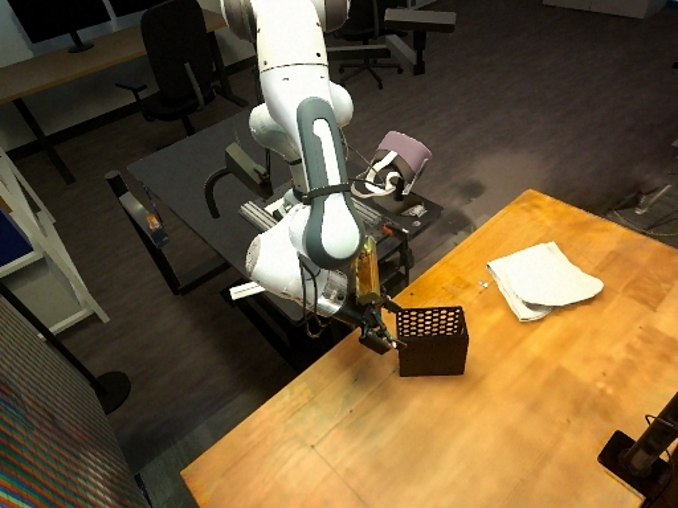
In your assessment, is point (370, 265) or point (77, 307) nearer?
point (370, 265)

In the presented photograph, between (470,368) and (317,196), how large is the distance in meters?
0.535

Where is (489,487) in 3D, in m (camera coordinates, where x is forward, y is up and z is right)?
(0.755, -0.407, 0.262)

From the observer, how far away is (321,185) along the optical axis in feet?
2.085

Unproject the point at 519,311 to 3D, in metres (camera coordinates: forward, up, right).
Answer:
(0.989, -0.131, 0.412)

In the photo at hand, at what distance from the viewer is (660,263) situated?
3.483 feet

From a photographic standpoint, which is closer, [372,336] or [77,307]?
[372,336]

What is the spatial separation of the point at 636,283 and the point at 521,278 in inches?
10.42

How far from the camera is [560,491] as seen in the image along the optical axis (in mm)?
738

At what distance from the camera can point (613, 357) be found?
90.0 cm

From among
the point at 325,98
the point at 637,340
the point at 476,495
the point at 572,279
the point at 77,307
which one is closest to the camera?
the point at 325,98

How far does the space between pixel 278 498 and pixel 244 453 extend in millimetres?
113

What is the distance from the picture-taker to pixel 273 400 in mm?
921

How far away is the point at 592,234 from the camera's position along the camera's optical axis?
115.8 centimetres

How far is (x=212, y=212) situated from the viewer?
1.220 meters

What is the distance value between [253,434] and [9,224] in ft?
5.341

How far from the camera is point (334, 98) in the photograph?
100.3 cm
